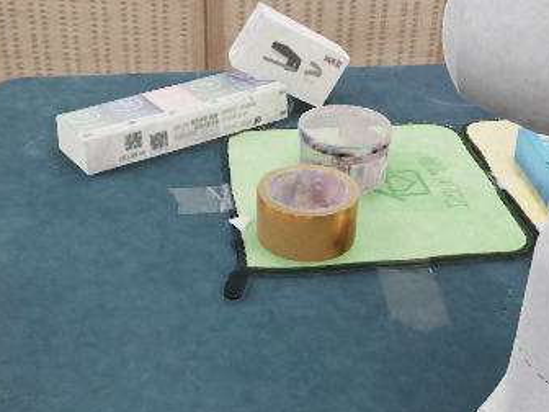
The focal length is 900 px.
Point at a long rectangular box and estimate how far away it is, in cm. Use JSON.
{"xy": [134, 126], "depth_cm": 101.5}
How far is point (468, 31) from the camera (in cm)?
46.1
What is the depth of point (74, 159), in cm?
102.2
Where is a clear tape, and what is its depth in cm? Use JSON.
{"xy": [415, 306], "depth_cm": 82.7}
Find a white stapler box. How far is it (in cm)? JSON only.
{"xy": [273, 40], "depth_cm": 111.1}
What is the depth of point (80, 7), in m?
1.630
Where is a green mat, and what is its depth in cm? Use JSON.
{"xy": [415, 193], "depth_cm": 99.1}
